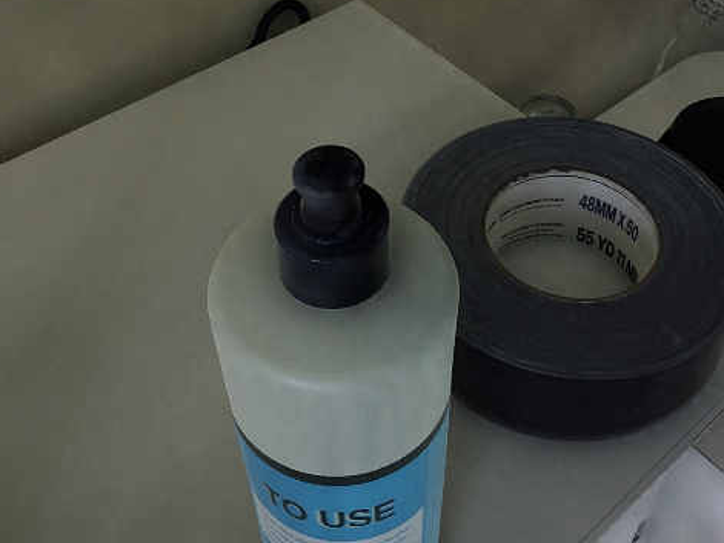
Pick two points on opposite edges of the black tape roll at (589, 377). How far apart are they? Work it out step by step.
Real size: about 15.8 cm
Edges: (547, 115), (629, 435)
Apparent size = sqrt((629 - 547)^2 + (435 - 115)^2) = 330 px
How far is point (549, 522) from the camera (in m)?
0.361
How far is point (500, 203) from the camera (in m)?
0.430
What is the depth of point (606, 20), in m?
0.936
